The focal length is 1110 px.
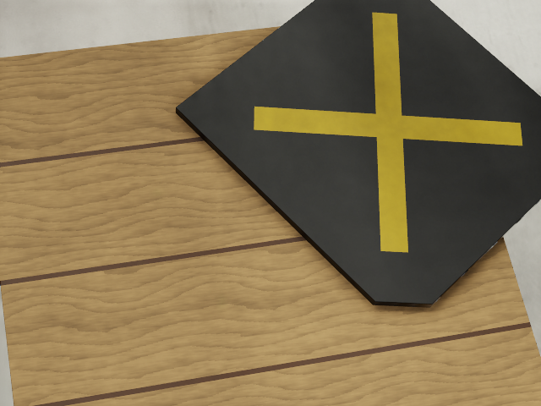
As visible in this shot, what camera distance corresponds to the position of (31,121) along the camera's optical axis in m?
0.451

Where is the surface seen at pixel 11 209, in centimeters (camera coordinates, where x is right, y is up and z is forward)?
(-10.1, -0.2, 43.4)

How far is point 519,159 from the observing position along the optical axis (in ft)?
1.519

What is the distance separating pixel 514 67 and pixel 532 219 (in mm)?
92

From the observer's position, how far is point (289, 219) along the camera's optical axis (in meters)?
0.441

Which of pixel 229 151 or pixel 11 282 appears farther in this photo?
pixel 229 151

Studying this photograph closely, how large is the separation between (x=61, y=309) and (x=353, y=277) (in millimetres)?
113

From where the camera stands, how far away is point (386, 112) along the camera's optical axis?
1.528ft

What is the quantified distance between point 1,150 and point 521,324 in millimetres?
218

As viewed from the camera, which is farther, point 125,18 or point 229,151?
point 125,18

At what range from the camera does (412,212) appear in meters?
0.447

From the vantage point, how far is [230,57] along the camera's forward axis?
474 mm

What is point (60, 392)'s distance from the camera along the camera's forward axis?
1.331 ft

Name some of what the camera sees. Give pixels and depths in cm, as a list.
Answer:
- dark grey slab (317, 105): 46.4 cm

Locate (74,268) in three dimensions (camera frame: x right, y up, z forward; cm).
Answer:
(-7.5, -2.5, 42.6)

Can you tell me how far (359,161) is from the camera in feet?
1.491

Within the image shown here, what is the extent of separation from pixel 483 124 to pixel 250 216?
10.8 centimetres
